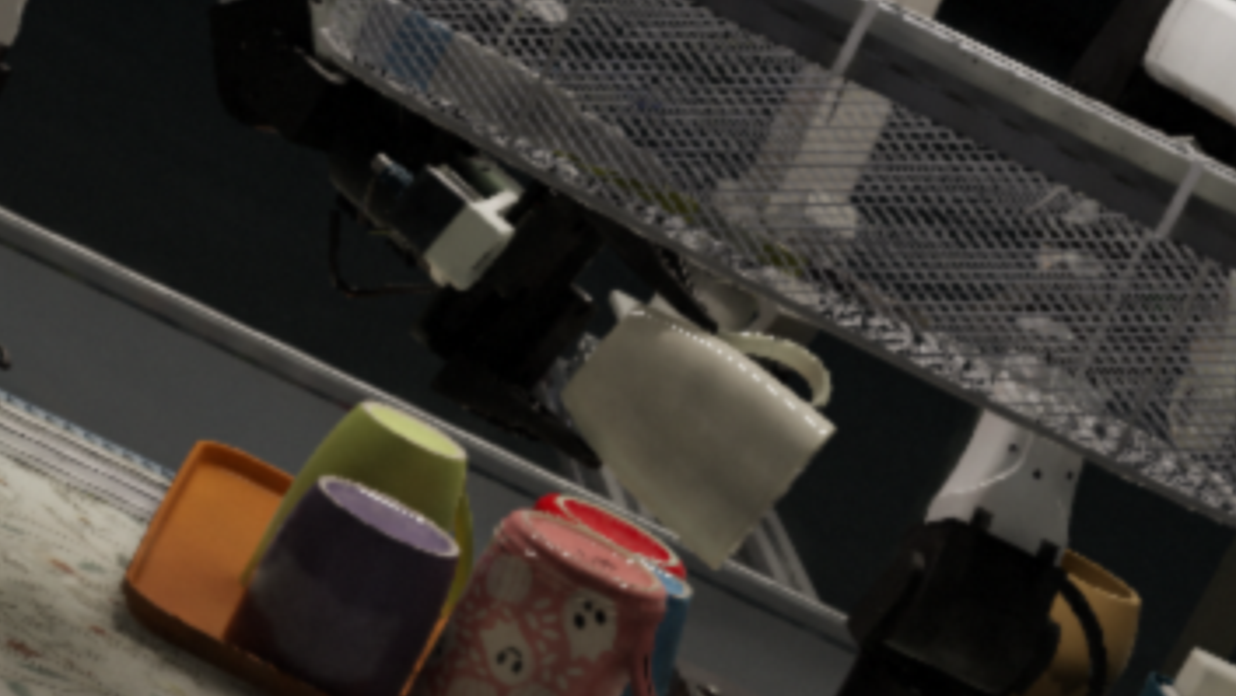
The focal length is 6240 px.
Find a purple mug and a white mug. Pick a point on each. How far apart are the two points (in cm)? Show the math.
Purple mug: pixel (365, 624), depth ≈ 285.0 cm
White mug: pixel (663, 428), depth ≈ 272.6 cm
Difference across the image ≈ 16.6 cm
Depth difference = 285.0 − 272.6 = 12.4 cm
Total distance = √(difference across the image² + depth difference²) = √(16.6² + 12.4²) = 20.7 cm
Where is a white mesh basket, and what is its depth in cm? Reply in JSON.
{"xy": [912, 365], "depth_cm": 233.7}
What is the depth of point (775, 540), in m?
3.829
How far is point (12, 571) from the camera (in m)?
2.837
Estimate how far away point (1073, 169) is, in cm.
229.8
